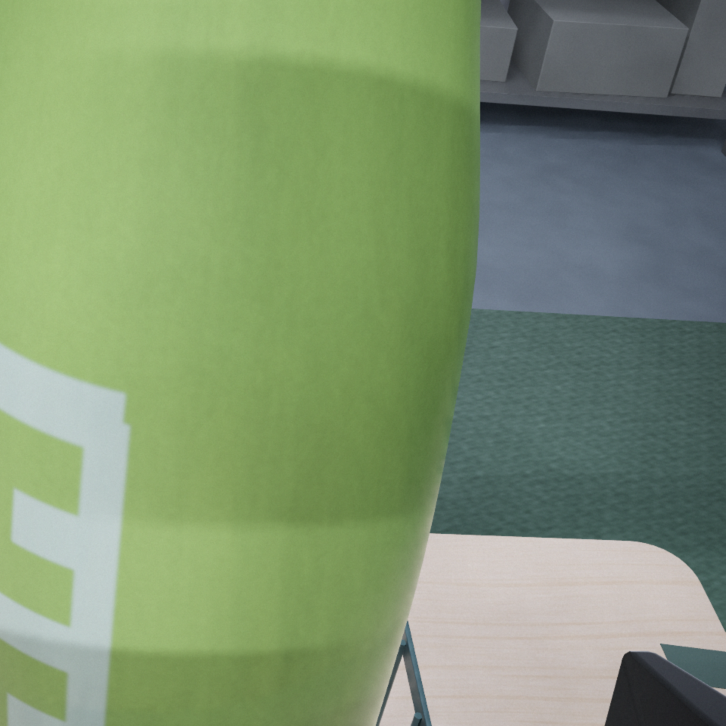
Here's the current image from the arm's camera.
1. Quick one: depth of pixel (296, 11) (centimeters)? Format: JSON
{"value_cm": 9.8}
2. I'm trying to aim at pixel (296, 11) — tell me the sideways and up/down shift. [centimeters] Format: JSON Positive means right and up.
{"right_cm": 1.1, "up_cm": 6.4}
